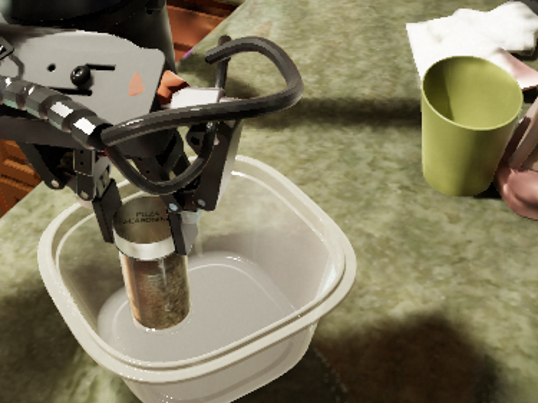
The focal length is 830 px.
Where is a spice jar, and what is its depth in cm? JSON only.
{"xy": [148, 296], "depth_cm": 51.7}
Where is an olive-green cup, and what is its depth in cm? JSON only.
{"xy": [472, 89], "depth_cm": 69.6}
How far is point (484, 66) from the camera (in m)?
0.683
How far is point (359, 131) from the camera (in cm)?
77.0
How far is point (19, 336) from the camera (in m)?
0.627
